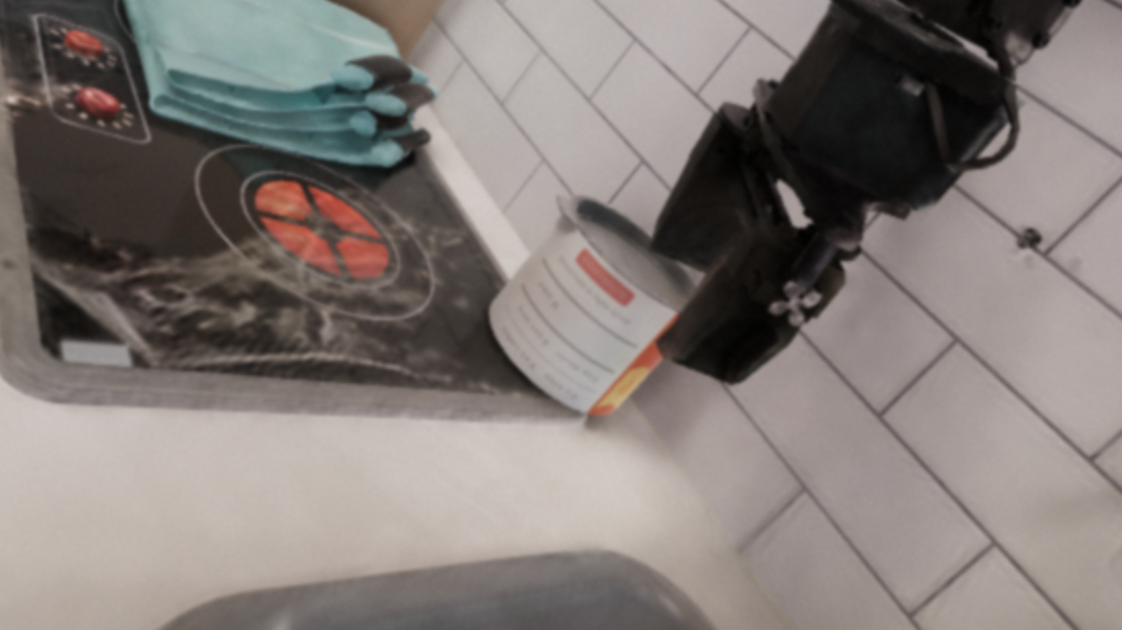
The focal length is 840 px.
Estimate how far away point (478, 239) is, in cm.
37.2
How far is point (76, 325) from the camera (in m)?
0.19
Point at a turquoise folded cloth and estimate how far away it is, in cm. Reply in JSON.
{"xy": [337, 78], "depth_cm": 33.1}
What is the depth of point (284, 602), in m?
0.17
